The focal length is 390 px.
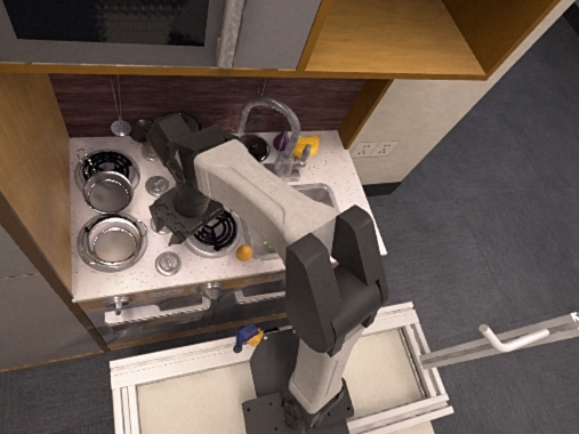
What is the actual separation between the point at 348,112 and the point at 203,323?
732mm

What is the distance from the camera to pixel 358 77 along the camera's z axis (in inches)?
22.05

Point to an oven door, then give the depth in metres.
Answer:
(130,316), 0.821 metres

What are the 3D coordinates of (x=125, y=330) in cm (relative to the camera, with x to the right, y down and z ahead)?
(-45.1, 31.2, 103.2)

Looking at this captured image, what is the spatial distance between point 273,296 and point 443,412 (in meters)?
0.43

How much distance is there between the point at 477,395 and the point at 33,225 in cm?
155.2

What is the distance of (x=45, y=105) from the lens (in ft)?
2.11

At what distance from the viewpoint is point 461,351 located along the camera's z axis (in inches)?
28.18

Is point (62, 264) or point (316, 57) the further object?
point (62, 264)

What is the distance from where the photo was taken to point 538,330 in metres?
0.55

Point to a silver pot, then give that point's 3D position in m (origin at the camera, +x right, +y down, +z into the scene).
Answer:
(107, 189), at (-0.377, -0.057, 0.792)

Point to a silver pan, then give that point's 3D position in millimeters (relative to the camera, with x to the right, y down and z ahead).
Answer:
(110, 242), at (-350, 51, 739)

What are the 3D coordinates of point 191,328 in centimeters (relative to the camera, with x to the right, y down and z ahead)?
(-30.2, 34.3, 116.7)

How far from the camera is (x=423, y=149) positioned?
1508 mm

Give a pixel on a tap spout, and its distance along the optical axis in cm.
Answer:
(244, 107), 81.5 cm

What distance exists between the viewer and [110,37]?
404 mm

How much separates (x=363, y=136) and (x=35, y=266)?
3.446 ft

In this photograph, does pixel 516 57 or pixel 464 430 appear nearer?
pixel 516 57

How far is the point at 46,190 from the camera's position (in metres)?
0.59

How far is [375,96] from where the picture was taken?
90.9cm

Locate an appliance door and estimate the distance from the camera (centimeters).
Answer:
[236,299], 90.8 centimeters

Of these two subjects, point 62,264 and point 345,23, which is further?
point 62,264
